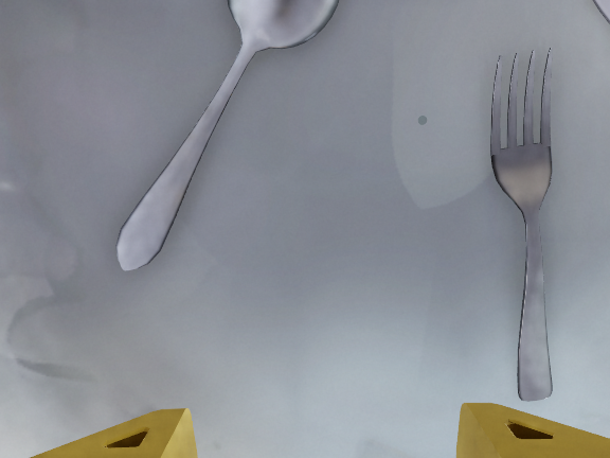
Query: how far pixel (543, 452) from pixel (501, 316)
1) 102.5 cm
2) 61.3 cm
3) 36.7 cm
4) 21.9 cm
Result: 4) 21.9 cm
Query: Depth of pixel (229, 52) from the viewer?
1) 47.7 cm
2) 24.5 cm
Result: 2) 24.5 cm
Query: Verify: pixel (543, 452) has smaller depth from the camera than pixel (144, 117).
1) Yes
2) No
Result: 1) Yes
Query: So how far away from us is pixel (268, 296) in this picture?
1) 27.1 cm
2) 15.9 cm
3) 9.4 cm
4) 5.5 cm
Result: 1) 27.1 cm
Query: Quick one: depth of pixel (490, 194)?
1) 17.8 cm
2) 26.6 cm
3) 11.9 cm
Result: 2) 26.6 cm
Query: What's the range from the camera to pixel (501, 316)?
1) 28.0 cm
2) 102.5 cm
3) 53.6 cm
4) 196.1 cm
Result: 1) 28.0 cm
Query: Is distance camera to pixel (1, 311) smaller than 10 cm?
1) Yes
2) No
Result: 2) No
